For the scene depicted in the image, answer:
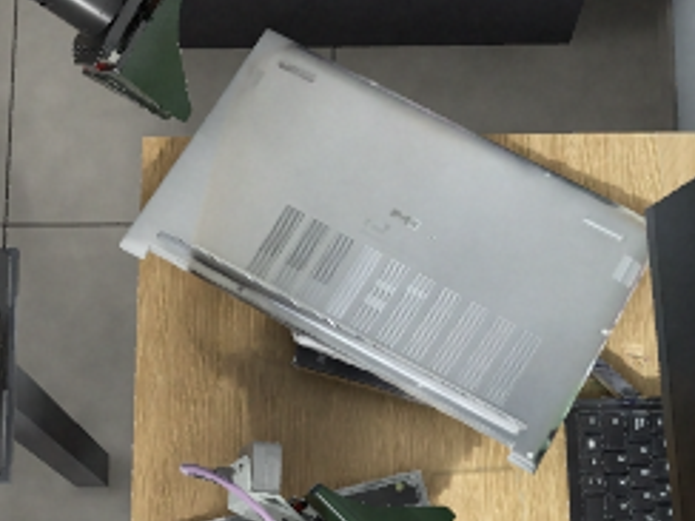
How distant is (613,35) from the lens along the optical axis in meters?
2.381

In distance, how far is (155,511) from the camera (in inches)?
58.17

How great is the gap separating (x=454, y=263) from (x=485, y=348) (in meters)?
0.081

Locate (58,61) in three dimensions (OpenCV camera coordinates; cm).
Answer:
(-39.8, -27.6, 237.6)

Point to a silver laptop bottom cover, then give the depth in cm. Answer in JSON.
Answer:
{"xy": [539, 294], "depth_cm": 148.4}

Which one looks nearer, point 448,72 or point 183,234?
point 183,234

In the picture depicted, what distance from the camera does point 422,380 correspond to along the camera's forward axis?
1.442 metres

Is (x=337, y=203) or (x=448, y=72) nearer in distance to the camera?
(x=337, y=203)

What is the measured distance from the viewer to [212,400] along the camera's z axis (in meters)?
1.501

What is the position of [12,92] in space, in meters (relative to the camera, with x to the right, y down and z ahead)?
(-0.460, -0.232, 2.367)

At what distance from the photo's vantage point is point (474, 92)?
236.2 cm

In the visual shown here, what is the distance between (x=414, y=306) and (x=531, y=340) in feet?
0.329

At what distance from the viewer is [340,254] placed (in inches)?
58.60

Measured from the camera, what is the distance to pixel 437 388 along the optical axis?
1.440 metres

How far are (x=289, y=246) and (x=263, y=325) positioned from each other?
79 mm

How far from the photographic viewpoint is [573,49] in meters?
2.376

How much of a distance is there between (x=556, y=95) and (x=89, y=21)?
1078 mm
